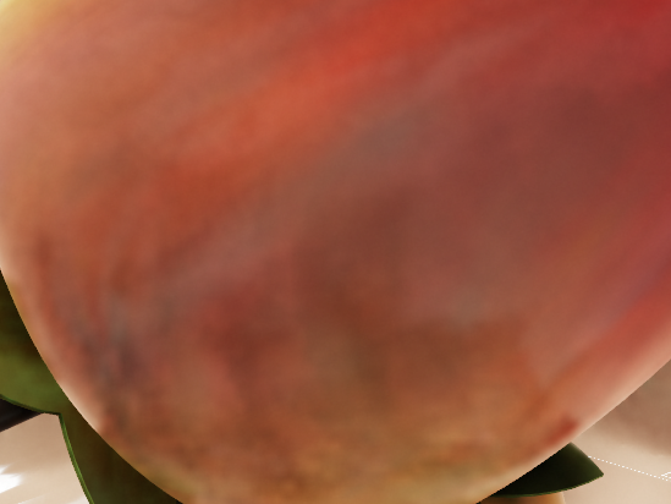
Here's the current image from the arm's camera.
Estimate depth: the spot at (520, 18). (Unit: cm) 4.5 centimetres
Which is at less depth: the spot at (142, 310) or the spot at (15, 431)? The spot at (142, 310)
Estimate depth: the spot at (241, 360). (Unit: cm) 4.6 centimetres
